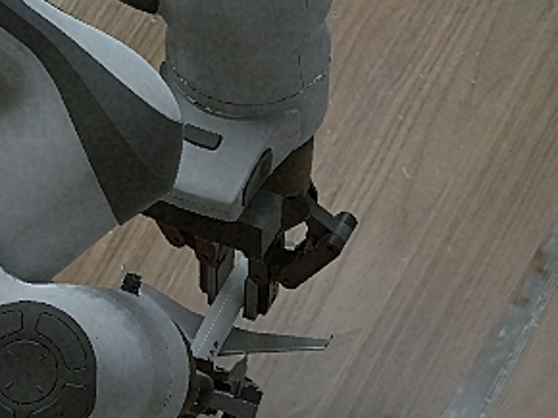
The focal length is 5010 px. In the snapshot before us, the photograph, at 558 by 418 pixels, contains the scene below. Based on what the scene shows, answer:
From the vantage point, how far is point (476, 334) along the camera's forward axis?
2909 mm

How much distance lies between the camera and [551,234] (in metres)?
2.958

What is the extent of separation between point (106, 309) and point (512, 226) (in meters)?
0.543

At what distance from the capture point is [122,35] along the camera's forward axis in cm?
304.7

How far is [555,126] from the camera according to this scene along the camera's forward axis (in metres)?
3.011

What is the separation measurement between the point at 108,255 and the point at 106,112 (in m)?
0.493

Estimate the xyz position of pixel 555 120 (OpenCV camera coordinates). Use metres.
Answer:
(0.166, -0.053, 3.014)

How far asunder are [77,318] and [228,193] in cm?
20.6

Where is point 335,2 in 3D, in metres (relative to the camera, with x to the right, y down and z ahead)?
(0.035, -0.126, 3.069)

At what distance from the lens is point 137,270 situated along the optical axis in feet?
9.620

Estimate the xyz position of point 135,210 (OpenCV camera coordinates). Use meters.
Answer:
(-0.071, 0.001, 2.491)

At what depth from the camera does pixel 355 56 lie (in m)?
3.042

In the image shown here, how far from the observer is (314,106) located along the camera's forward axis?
104.18 inches

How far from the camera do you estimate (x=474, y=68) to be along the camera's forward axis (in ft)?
9.969

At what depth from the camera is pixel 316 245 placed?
2730 mm

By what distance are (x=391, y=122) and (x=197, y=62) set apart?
0.414 meters
